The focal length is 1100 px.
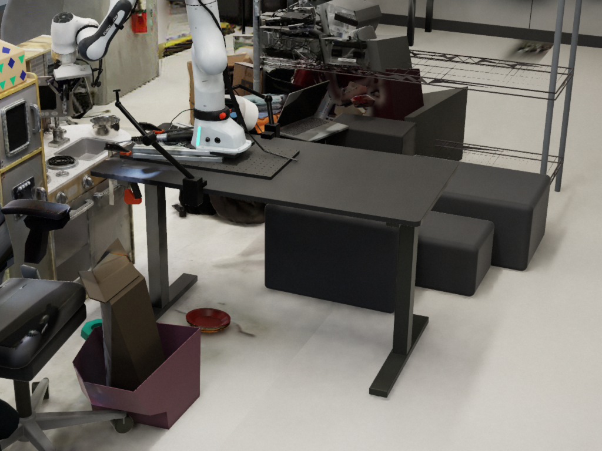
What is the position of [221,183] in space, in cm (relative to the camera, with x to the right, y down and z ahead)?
(-27.9, -14.7, 383.2)

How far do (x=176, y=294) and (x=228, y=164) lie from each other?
0.781 metres

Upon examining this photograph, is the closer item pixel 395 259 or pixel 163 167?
pixel 163 167

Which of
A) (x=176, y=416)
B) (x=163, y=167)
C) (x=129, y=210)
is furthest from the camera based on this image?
(x=129, y=210)

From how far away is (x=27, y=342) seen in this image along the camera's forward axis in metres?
3.170

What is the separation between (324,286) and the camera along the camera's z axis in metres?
4.520

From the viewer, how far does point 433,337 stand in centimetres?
428.8

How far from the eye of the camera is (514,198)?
4.783 metres

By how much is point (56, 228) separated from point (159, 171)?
0.572 m

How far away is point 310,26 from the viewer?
534.8cm

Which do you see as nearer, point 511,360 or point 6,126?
point 6,126

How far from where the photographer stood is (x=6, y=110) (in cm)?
375.8

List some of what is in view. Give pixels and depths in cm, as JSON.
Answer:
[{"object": "cardboard box", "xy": [132, 367], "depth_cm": 354.8}, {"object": "laptop", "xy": [301, 101], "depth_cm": 515.3}]

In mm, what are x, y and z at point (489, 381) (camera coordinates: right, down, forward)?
(687, 569, 3997)

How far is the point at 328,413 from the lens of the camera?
3.791 metres

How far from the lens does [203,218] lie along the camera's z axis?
17.469 feet

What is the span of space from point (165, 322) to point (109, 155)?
0.728 meters

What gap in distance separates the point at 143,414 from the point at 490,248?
1.806m
